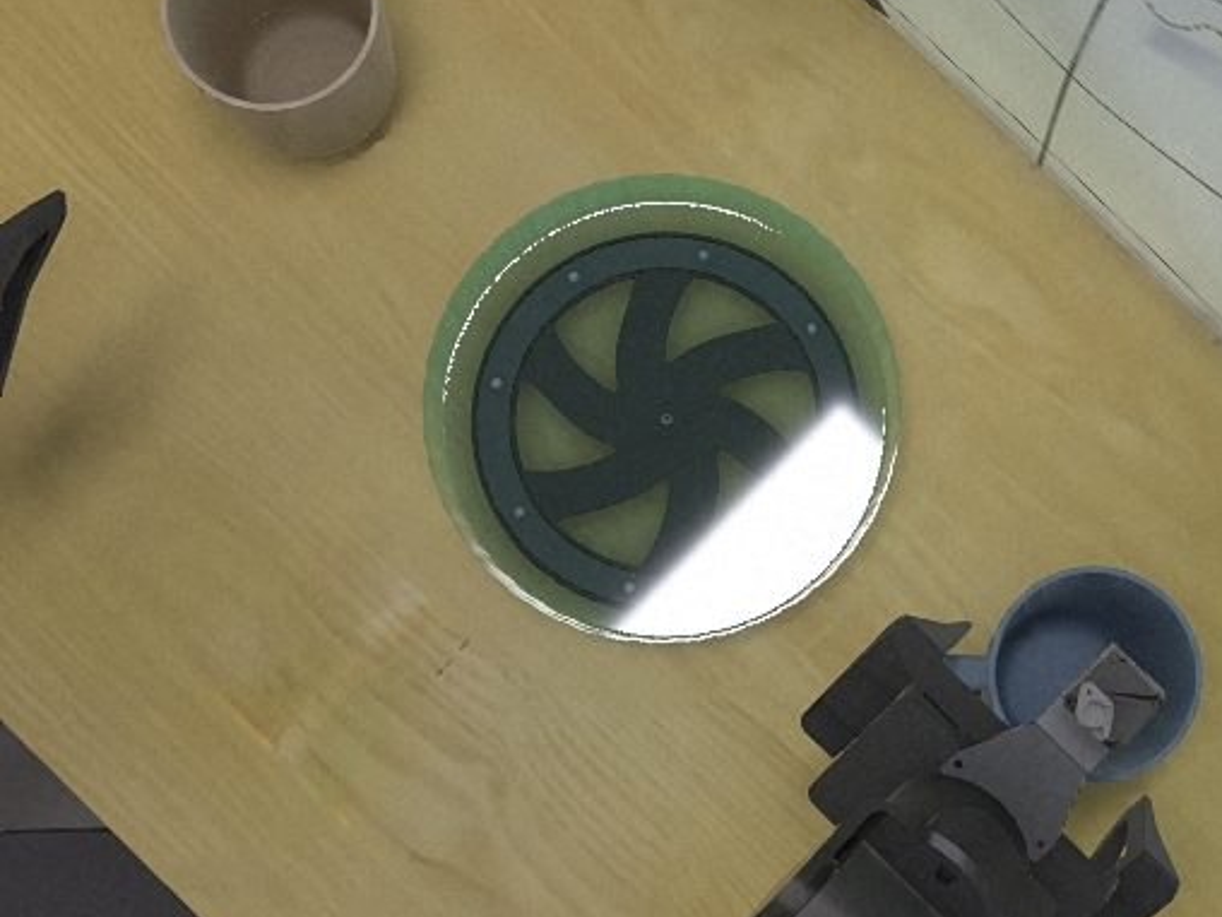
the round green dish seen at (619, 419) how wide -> 21.1 cm
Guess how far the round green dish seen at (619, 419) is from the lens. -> 96.7 cm
